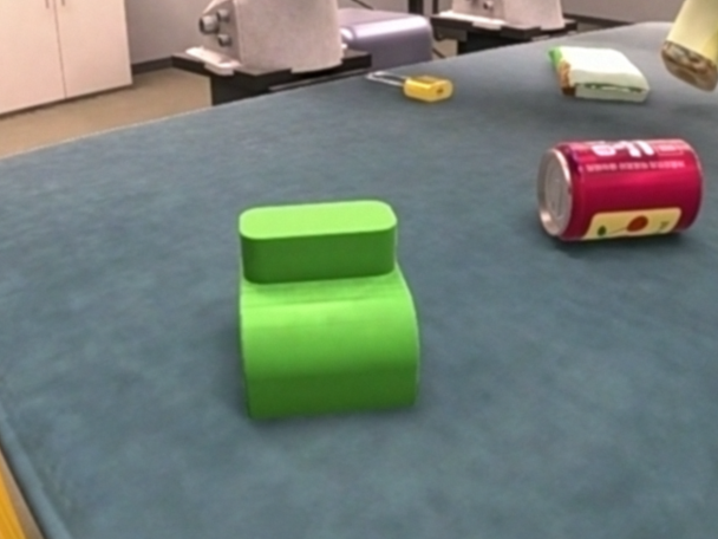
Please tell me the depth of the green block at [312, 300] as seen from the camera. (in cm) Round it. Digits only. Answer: 24
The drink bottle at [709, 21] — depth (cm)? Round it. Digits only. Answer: 55
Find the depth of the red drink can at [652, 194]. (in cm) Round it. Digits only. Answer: 34
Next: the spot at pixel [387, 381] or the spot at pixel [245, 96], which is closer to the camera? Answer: spot at pixel [387, 381]
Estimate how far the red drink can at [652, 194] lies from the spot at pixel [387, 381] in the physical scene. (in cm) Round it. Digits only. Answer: 19
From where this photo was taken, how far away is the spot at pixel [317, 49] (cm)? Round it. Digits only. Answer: 73
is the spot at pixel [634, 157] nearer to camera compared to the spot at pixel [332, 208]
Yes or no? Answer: No
